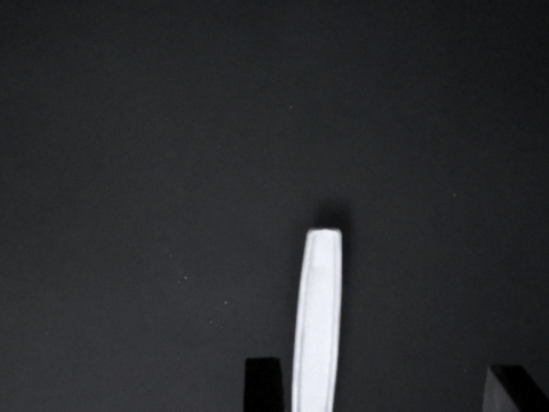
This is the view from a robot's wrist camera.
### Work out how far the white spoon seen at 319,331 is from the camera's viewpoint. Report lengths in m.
0.230 m

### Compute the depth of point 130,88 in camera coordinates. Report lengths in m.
0.205 m

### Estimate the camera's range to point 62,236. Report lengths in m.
0.219 m

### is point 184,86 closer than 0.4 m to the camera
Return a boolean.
True

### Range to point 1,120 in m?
0.207 m

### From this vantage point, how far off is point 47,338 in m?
0.231 m

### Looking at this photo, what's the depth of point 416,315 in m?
0.234 m

